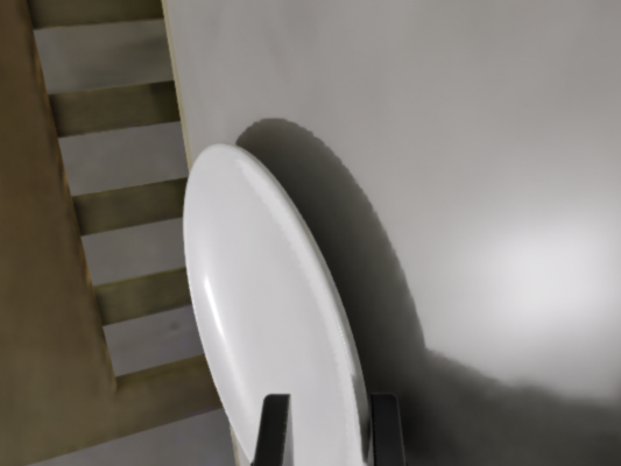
<question>Checking: how far is the spot at (619,106) from my camera right now (mm)?</question>
<answer>70</answer>
<question>Range to the spot at (599,190) (mm)?</question>
<answer>74</answer>
<question>How far is the spot at (78,382) from me, looking through this camera (mm)?</question>
<answer>334</answer>
<question>Need depth of the spot at (362,296) from the camera. Measure in mm.</question>
<answer>138</answer>
<question>the spot at (297,65) further from lens than the spot at (23,452)</question>
<answer>no</answer>
<question>Taking 300mm as the threshold, is the spot at (334,459) beyond it from the camera?</question>
<answer>no</answer>
